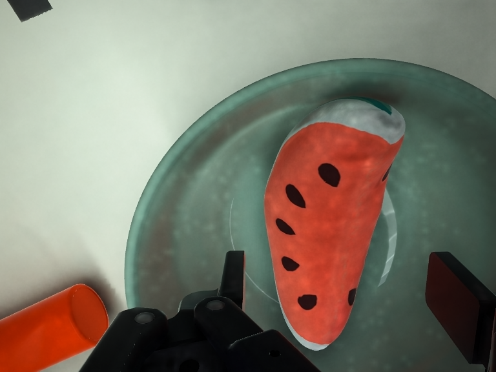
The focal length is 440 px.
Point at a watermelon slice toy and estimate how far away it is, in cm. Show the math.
Position in the image: (307, 250)
Endpoints: (264, 200), (372, 233)
Span in pixels = √((372 − 264)² + (233 − 200)²) = 113 px
Real span ≈ 5.1 cm
Depth = focal length × real span / span in pixels = 440 × 5.1 / 113 = 19.9 cm
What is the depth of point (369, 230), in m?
0.195
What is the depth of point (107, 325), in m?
0.256
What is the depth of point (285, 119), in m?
0.195
